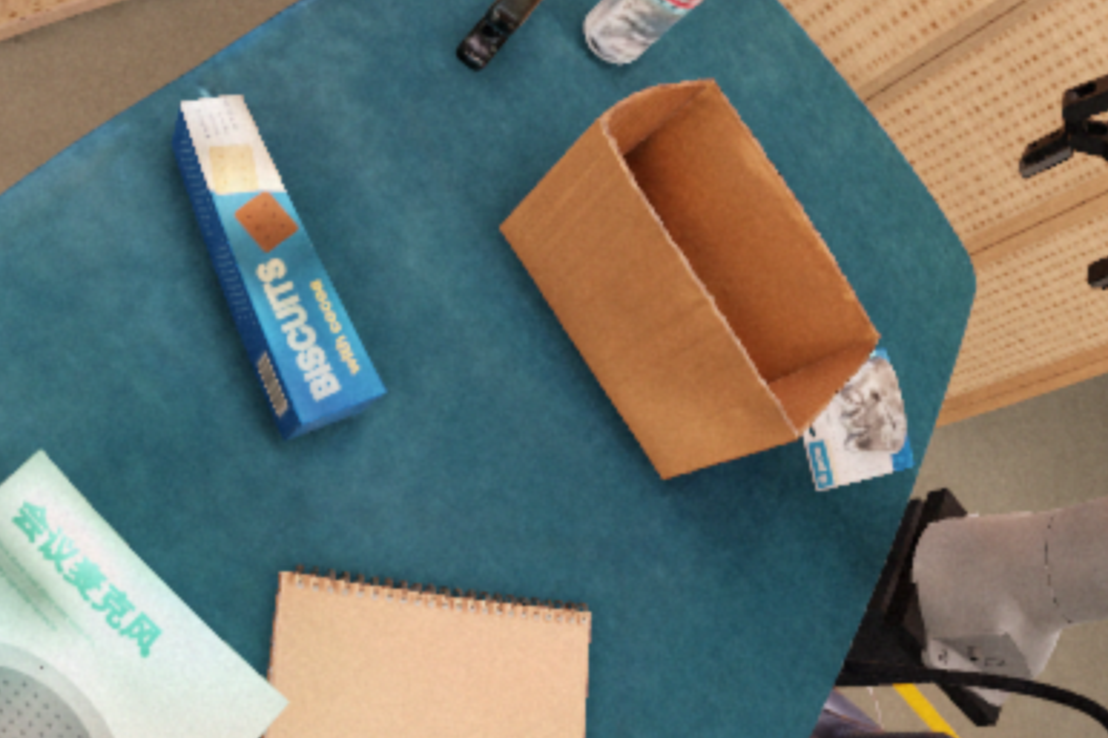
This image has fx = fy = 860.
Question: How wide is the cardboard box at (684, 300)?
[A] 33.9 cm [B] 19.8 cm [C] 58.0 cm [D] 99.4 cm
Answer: [B] 19.8 cm

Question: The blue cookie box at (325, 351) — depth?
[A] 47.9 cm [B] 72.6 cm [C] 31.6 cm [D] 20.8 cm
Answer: [A] 47.9 cm

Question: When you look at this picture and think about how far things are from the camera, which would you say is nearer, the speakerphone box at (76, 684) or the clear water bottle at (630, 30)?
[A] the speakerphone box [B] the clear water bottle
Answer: [A] the speakerphone box

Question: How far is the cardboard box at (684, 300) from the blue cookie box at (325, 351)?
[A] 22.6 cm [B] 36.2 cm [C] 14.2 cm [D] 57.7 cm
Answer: [A] 22.6 cm

